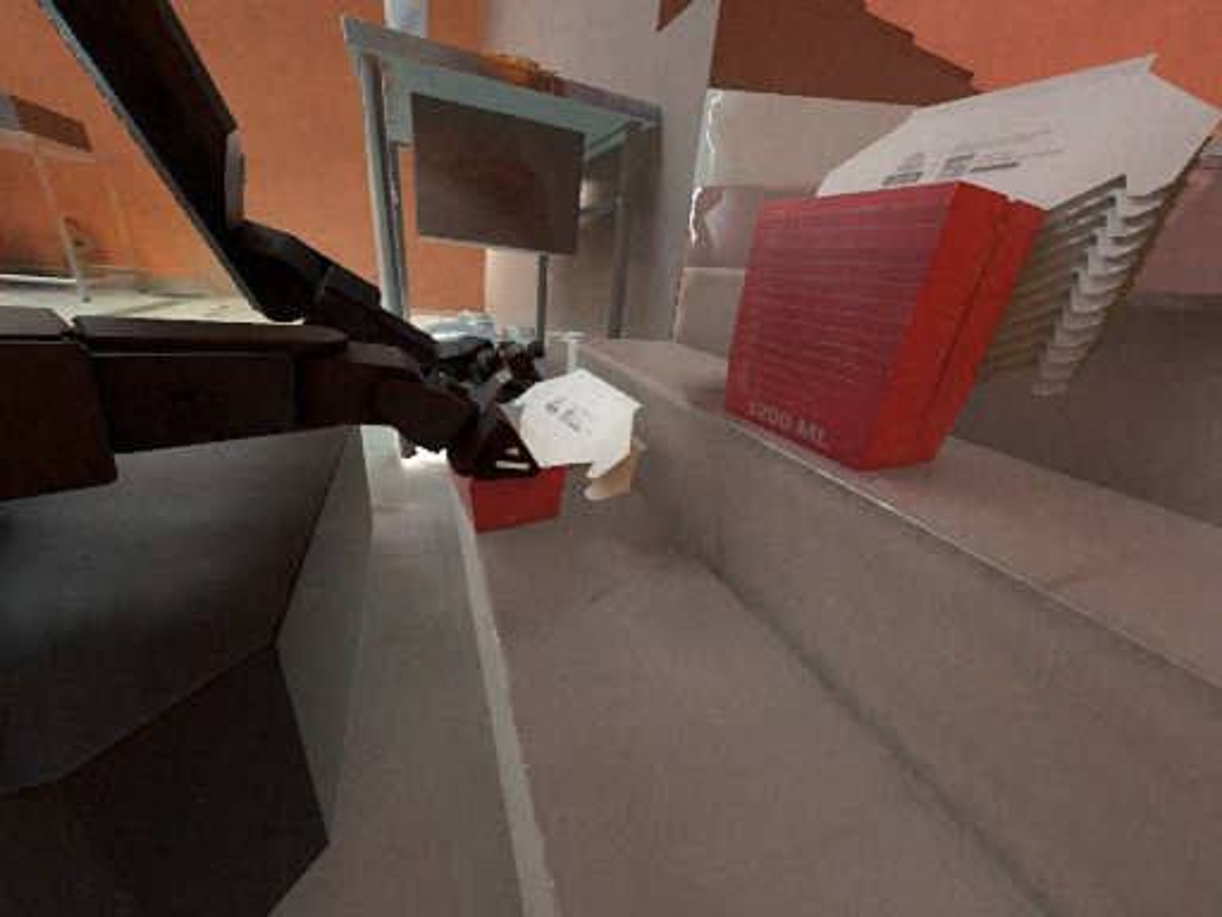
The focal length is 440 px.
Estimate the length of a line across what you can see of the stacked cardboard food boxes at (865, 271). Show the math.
True size ≈ 18.2 cm
Edges: (747, 262), (975, 280)
Size in pixels = √((975 - 747)² + (280 - 262)²) = 229 px
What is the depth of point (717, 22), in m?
0.79
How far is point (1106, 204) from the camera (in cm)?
30.6
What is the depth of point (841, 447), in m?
0.36
